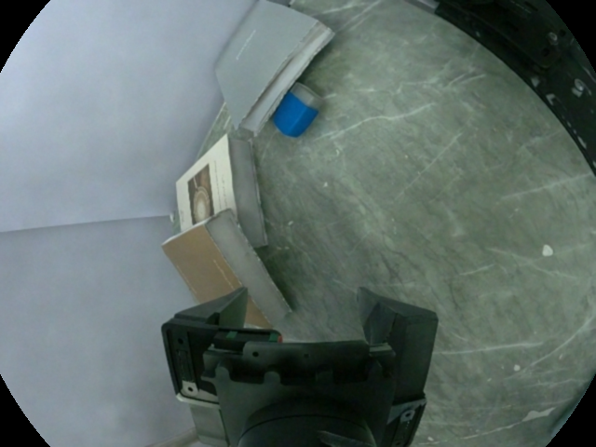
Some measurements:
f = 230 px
distance from camera to the light grey book at column 268, row 35 - 208 mm.
sensor-to-small blue block at column 292, row 108 distance - 225 mm.
3D distance between the spot at column 96, row 292 and the light grey book at column 268, row 35 - 617 mm.
the spot at column 480, row 112-the spot at column 303, row 206 closer to camera - The spot at column 480, row 112.
the spot at column 96, row 292 compared to the spot at column 350, row 47, nearer - The spot at column 350, row 47.
Euclidean the spot at column 480, row 112–the small blue block at column 292, row 108 - 183 mm.
distance camera to the spot at column 417, row 111 - 163 mm.
depth at the spot at column 375, row 314 - 135 mm.
